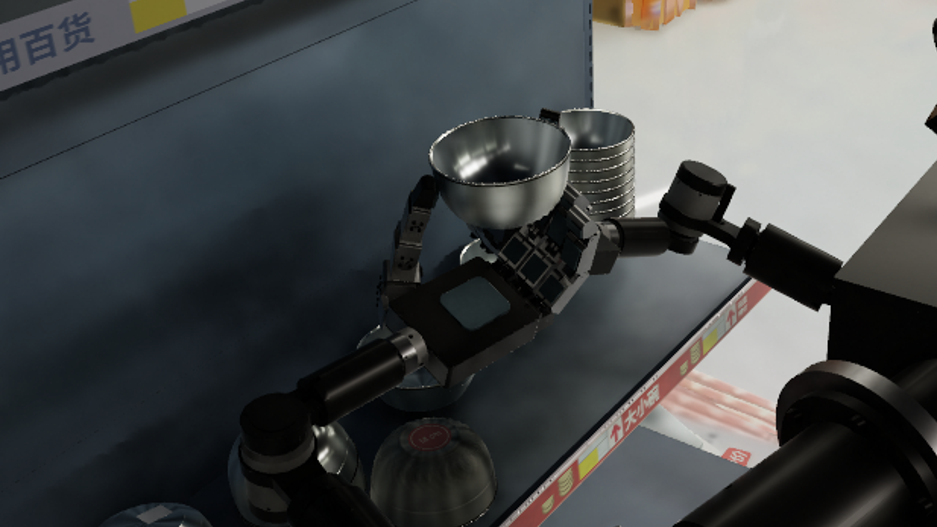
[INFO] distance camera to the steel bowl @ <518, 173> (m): 1.3
